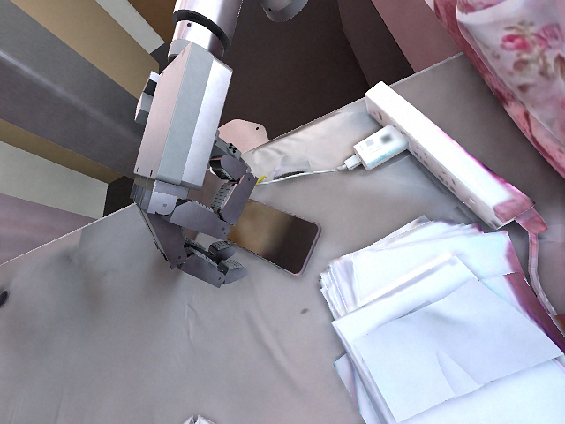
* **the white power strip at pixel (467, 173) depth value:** 24.4 cm
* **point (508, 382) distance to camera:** 19.2 cm
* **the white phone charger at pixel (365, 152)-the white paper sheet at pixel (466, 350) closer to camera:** The white paper sheet
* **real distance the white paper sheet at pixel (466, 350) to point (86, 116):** 66.6 cm
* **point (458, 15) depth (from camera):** 26.9 cm
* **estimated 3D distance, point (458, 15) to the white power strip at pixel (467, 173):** 18.8 cm
